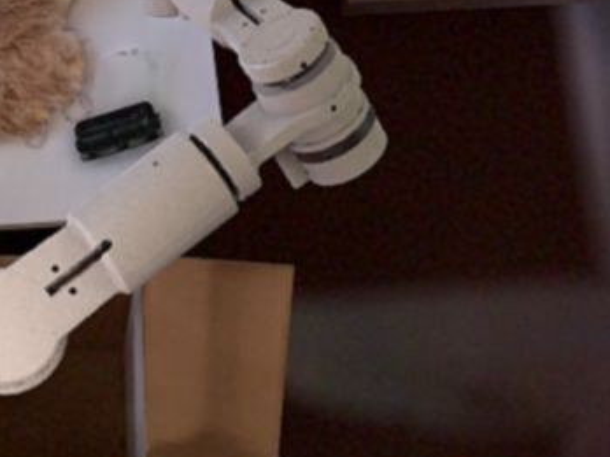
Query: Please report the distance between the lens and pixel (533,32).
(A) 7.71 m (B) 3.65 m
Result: B
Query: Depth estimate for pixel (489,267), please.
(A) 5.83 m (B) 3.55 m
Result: B
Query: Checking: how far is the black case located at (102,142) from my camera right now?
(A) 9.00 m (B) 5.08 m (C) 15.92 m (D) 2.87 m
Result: D
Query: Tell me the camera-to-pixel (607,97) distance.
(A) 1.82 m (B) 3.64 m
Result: B
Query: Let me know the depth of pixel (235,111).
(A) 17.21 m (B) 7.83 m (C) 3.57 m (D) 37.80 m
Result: C
